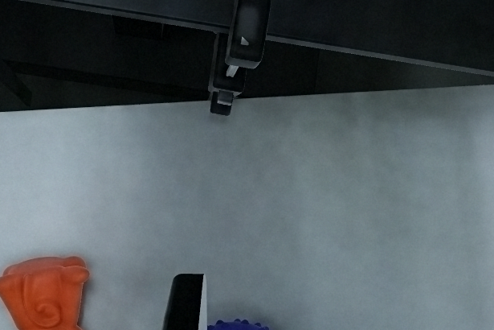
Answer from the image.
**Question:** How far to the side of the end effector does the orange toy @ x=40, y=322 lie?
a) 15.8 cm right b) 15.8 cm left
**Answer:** b

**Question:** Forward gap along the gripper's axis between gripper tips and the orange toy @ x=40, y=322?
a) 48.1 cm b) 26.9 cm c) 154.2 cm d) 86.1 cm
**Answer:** b

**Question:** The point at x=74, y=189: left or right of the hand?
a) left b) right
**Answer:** a

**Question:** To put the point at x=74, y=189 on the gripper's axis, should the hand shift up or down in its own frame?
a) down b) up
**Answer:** a

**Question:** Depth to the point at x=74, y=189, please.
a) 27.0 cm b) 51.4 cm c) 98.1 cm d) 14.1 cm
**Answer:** b

